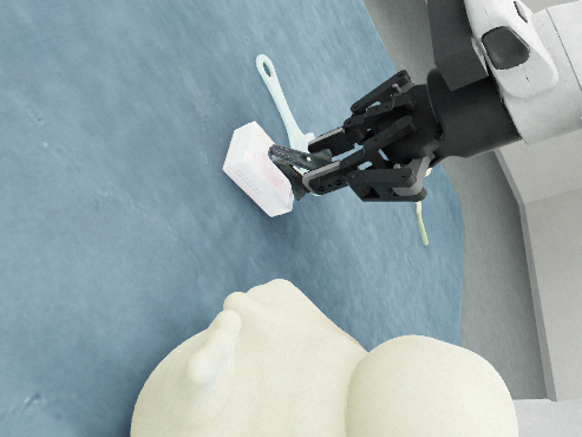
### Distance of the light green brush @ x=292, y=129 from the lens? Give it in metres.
0.577 meters or so.

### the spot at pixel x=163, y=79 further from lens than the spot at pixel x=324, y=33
No.

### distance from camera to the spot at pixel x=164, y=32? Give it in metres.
Somewhere near 0.443 meters.

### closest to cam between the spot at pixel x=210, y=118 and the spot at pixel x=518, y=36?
I'd say the spot at pixel x=518, y=36.

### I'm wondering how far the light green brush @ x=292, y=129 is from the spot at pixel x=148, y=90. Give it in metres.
About 0.201 meters apart.

